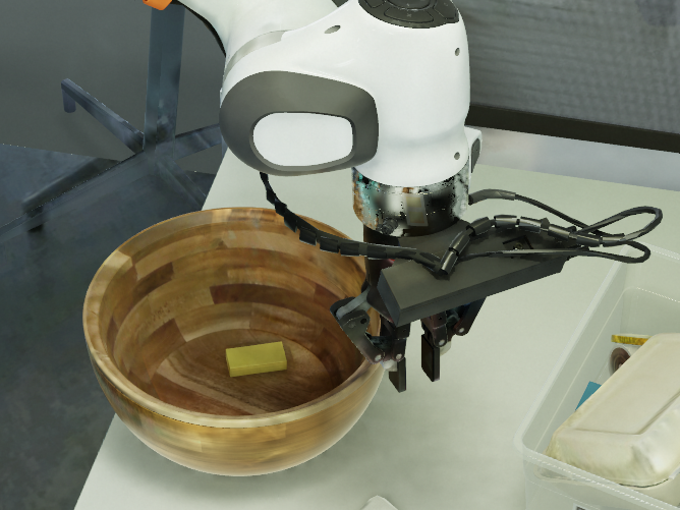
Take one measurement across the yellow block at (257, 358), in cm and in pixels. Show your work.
Real span ≈ 6.2 cm
Opposite edges: (227, 363), (285, 355)
Span in the image = √((285 - 227)² + (363 - 355)²) = 59 px
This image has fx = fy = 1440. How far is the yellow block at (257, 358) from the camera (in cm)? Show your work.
Depth = focal length · real span / span in the image = 1440 · 6.2 / 59 = 151.3 cm
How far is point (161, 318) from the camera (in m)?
1.517
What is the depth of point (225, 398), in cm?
148.1
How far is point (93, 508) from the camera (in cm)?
140.1
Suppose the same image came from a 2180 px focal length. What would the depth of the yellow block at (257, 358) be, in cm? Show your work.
Depth = focal length · real span / span in the image = 2180 · 6.2 / 59 = 229.1 cm
